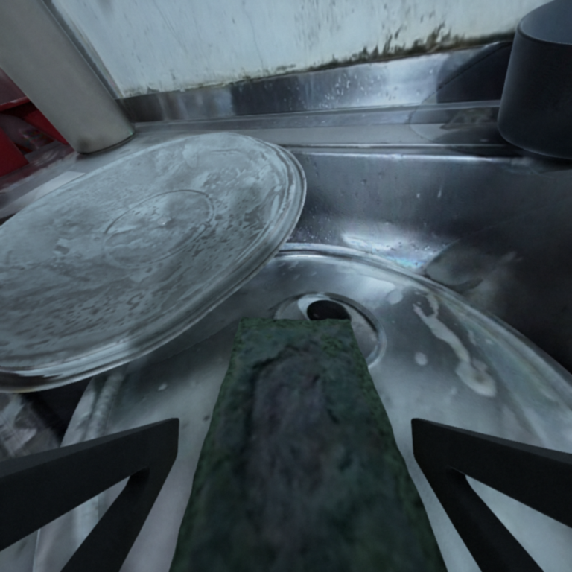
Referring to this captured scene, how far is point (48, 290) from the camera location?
153 mm

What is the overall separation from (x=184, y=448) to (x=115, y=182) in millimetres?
326

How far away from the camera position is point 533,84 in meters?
0.114

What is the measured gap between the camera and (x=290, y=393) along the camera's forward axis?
0.078 m

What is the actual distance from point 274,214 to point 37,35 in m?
0.437

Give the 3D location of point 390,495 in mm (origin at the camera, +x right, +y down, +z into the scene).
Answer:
(32, 65, 55)

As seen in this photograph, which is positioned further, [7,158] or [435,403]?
[7,158]

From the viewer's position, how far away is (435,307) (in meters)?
0.171

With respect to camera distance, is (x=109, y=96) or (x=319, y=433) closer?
(x=319, y=433)

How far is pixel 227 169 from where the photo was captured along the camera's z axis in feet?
0.747

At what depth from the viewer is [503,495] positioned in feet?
0.240

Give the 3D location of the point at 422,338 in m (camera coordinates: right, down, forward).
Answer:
(0.102, 0.039, 0.134)

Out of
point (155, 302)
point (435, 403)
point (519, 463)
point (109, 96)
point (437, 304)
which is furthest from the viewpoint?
point (109, 96)

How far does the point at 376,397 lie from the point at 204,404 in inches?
3.42

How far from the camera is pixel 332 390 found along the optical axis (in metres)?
0.080

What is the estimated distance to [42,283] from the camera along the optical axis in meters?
0.158

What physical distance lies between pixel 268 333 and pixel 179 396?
0.061 meters
